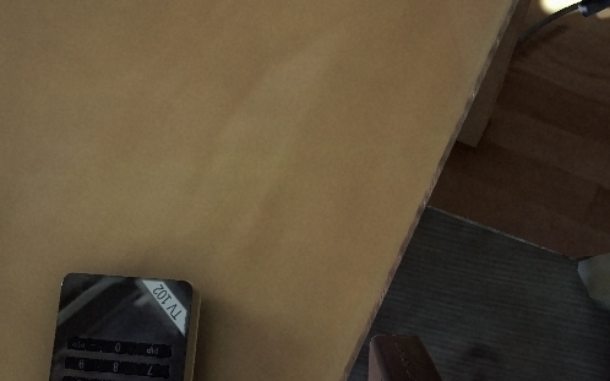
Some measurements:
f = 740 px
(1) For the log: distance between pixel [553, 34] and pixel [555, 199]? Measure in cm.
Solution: 24.2
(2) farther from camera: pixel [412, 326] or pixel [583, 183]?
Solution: pixel [583, 183]
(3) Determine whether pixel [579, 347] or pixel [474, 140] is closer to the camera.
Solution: pixel [579, 347]
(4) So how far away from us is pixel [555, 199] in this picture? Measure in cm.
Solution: 103.0
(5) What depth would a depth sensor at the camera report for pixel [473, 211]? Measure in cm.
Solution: 104.1
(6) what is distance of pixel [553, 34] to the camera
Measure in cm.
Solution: 108.5
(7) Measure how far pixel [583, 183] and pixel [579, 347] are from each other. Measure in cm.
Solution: 55.1
